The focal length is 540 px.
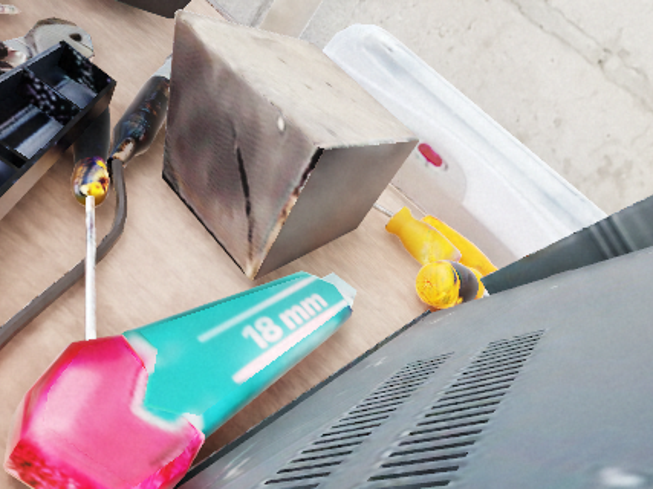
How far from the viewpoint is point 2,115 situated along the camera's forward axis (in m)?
0.186

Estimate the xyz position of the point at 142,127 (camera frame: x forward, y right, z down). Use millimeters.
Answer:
(238, -81, -52)

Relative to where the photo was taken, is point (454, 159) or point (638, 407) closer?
point (638, 407)

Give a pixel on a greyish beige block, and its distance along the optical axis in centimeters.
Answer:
(285,136), 20.7 centimeters

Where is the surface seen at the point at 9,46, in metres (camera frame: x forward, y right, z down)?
(0.235, -0.138, -0.087)

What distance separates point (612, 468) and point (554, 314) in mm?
117

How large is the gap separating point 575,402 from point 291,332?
0.107 m

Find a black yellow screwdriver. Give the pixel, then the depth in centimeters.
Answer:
(94, 139), 21.3 centimeters

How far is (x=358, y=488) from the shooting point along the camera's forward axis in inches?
3.88

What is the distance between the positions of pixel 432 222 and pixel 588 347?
24.5 centimetres

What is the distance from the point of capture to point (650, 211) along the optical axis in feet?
0.841

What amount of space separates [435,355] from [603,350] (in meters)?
0.070

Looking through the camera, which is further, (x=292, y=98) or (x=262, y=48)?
(x=262, y=48)

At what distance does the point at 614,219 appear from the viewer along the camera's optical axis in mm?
263

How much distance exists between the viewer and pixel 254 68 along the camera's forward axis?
8.66 inches

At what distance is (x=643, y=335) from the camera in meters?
0.126

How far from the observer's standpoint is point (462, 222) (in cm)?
42.4

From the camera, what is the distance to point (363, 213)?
0.318 metres

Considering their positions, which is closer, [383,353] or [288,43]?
[383,353]

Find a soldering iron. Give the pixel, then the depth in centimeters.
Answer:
[136,132], 23.4 centimeters
